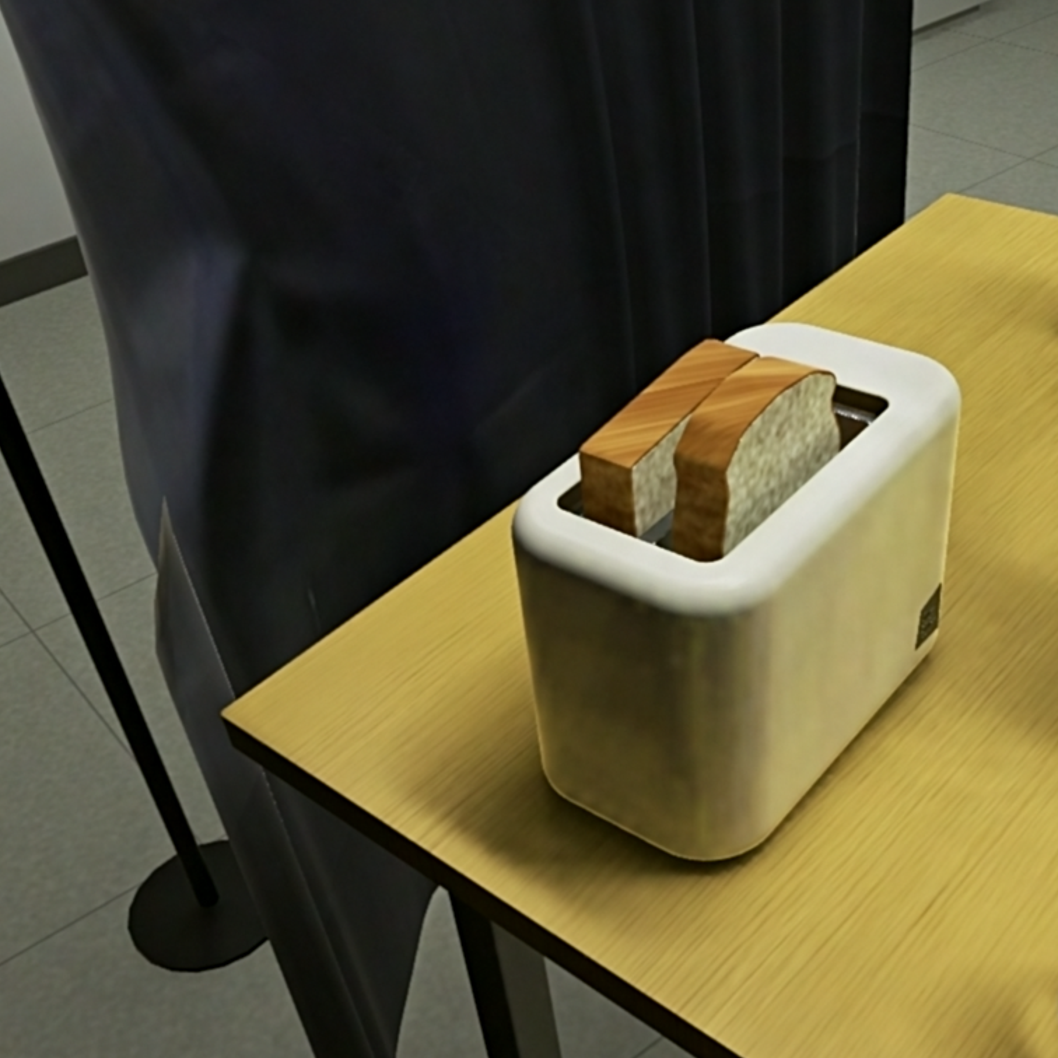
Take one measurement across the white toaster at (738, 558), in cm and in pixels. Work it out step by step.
Actual size: about 26.6 cm
Edges: (548, 777), (917, 354)
Size in pixels = sqrt((917 - 548)^2 + (777 - 354)^2) = 561 px
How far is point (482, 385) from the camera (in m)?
1.262
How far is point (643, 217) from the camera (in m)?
1.369
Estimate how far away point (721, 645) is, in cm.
54.1
